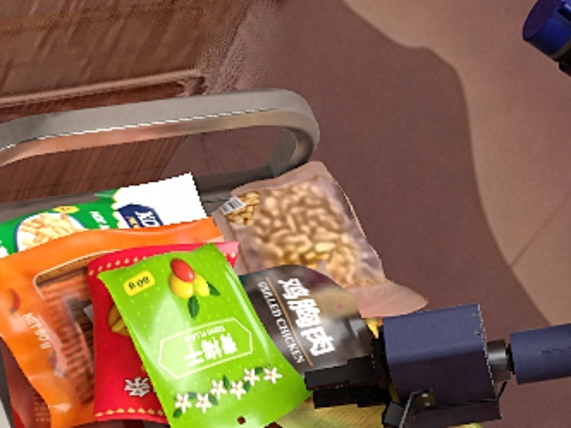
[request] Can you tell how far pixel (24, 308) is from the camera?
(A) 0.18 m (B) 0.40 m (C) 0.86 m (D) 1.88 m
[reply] D
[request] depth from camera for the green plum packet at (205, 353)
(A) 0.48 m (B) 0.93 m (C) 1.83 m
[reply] C
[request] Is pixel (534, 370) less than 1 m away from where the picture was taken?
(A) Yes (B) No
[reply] B
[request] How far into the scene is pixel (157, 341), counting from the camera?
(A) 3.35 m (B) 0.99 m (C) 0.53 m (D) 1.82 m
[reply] D
